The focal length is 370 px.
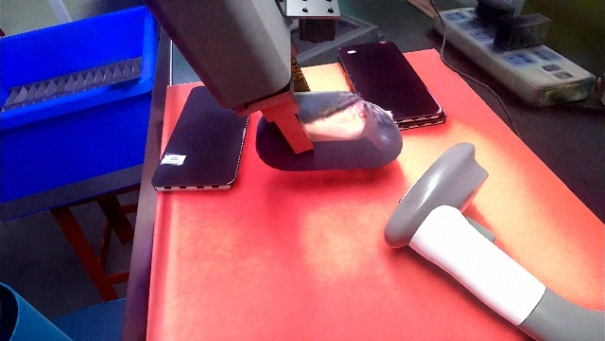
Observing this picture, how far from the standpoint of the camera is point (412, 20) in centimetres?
73.4

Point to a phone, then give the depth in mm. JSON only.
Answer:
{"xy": [374, 69], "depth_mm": 452}

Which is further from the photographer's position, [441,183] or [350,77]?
[350,77]

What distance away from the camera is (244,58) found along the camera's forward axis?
19.0cm

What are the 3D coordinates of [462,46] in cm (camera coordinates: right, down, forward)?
(26.2, -20.2, 61.1)

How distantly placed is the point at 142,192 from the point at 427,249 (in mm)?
326

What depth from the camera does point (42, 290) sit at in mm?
1211

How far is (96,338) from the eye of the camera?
79.8cm

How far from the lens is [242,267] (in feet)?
0.927

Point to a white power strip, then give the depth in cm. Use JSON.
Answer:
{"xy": [543, 86], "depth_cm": 47.8}

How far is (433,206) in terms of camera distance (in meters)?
0.251

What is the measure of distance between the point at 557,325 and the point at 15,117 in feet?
2.511

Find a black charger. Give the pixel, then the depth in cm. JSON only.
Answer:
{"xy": [492, 10], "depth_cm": 60.2}

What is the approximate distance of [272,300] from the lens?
10.31 inches

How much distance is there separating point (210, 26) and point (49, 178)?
2.405 feet

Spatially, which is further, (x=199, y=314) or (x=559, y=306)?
(x=199, y=314)

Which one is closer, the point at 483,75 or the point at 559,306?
the point at 559,306

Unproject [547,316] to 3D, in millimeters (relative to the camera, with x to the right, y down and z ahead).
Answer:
(144, 86, 220)

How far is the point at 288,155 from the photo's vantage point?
0.297 metres

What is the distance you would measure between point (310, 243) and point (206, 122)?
7.56 inches
